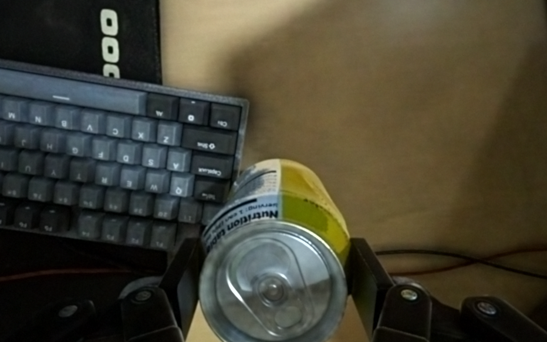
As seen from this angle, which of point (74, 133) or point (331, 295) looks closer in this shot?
point (331, 295)

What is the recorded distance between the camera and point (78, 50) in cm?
25.7

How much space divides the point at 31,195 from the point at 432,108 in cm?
32.6

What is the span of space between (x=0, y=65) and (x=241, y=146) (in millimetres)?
190

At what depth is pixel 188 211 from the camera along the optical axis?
254mm

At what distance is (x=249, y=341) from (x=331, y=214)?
5.8 centimetres

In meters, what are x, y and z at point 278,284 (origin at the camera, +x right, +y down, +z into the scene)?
(0.002, 0.042, 0.120)

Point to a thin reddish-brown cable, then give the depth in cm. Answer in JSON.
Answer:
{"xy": [60, 271], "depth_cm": 28.8}

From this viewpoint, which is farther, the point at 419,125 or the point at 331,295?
the point at 419,125

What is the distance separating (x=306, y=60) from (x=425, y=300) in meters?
0.215

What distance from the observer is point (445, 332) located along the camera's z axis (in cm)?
8.8

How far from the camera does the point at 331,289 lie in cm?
12.3

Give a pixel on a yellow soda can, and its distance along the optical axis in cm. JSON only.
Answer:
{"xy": [272, 265], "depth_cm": 12.2}

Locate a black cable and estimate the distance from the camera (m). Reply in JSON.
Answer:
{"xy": [382, 253], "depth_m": 0.299}

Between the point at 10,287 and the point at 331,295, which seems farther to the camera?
the point at 10,287

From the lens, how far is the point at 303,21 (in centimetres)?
25.8

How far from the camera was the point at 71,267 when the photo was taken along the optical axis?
0.991 ft

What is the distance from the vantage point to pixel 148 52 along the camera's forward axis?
258mm

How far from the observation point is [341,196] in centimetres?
29.1

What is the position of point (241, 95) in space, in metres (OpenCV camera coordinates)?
(-0.026, -0.063, 0.270)
